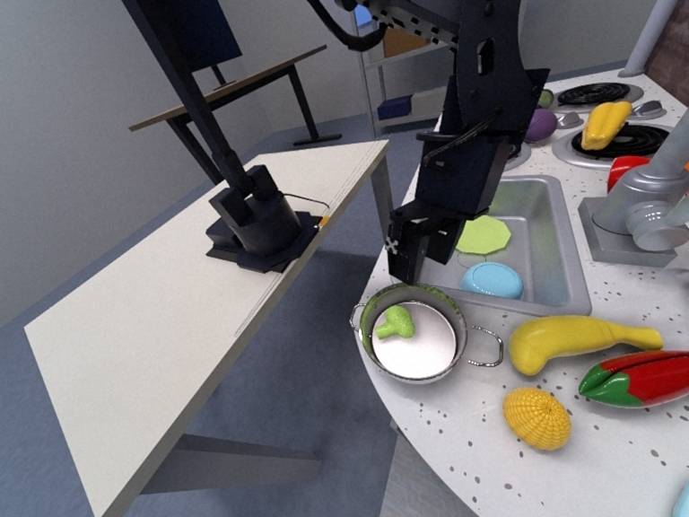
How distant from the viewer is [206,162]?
1.500m

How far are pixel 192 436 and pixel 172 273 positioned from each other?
0.947ft

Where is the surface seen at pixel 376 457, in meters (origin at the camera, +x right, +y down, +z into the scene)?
(0.082, 0.509, 0.558)

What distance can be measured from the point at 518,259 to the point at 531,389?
0.776 ft

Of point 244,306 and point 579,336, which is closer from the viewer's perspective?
point 579,336

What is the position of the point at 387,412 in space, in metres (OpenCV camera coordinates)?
(0.120, 0.434, 0.614)

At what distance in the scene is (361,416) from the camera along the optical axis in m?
0.624

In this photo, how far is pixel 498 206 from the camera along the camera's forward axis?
1.270 feet

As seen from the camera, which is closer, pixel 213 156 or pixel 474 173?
pixel 474 173

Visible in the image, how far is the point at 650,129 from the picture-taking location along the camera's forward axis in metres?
0.329

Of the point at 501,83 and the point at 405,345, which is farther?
the point at 405,345

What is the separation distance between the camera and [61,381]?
0.320 m

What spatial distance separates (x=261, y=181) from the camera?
0.346m

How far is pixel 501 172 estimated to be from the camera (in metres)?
0.140

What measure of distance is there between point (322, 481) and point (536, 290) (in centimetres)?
66.7

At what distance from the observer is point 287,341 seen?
0.857m

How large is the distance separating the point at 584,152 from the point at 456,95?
0.384 m

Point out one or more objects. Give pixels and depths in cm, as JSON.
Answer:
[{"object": "yellow banana", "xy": [561, 332], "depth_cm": 17.1}, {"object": "broccoli", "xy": [396, 321], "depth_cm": 22.5}, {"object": "red chili pepper", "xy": [649, 375], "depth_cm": 14.4}]
